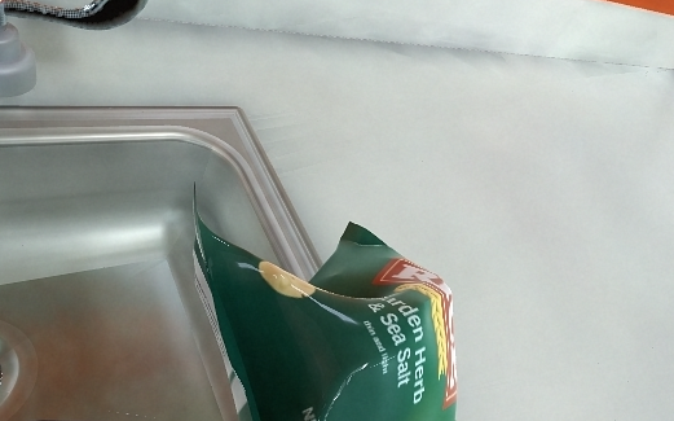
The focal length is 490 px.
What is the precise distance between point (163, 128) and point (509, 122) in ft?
1.51

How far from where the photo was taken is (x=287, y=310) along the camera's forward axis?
0.498ft

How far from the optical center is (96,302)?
0.40 meters

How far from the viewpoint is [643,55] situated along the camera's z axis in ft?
3.48

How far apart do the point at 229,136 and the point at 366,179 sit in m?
0.13

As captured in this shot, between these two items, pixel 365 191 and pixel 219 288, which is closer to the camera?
pixel 219 288

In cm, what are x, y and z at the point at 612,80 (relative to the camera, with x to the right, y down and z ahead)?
(50.3, -23.5, 95.8)

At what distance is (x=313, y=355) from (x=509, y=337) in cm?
31.7

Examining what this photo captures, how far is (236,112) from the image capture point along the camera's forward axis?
0.45m

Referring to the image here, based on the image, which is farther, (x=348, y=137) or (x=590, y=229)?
(x=590, y=229)

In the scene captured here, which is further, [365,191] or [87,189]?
[365,191]

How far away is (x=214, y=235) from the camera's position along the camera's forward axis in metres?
0.17

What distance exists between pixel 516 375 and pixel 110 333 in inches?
12.93

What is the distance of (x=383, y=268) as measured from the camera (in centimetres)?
21.2

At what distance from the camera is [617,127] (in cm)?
82.0

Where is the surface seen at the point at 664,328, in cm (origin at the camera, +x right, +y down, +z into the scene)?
(33.2, 12.1, 51.7)

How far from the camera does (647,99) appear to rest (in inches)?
38.30
